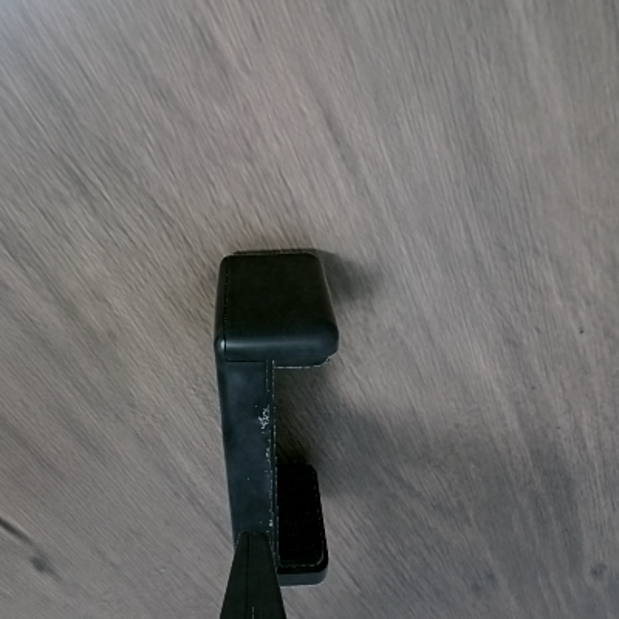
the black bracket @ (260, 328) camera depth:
108 mm
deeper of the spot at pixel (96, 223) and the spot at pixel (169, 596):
the spot at pixel (169, 596)
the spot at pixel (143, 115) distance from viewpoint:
116 mm
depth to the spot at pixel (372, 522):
196 mm
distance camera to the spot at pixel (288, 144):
123 mm
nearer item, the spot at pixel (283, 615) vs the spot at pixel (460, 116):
the spot at pixel (283, 615)
